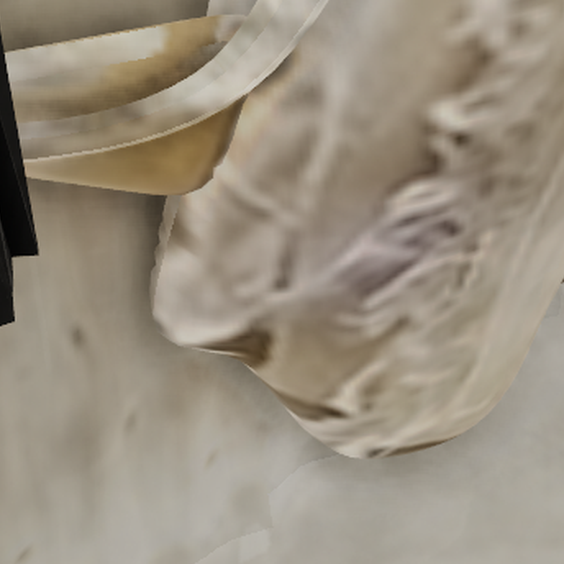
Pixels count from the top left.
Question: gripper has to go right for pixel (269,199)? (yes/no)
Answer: no

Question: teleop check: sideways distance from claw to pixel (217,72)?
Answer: 2.0 cm to the left

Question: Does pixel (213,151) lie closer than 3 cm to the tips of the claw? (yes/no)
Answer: no

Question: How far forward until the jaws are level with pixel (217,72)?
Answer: 3.9 cm

